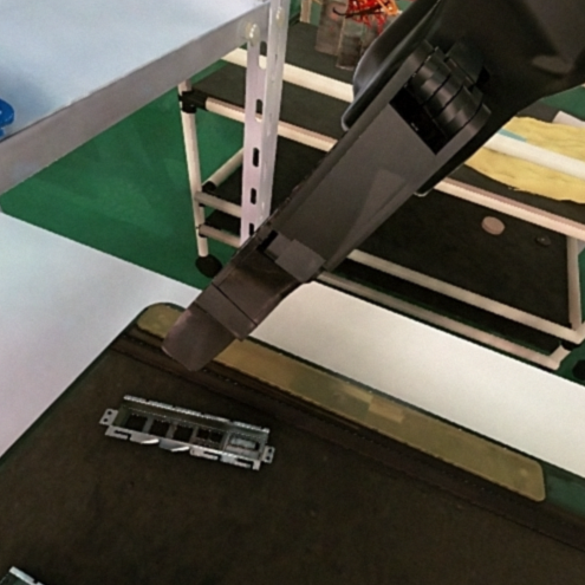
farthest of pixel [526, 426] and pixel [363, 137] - Pixel [526, 426].
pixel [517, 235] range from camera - 1.262 m.
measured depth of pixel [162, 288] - 0.625 m.
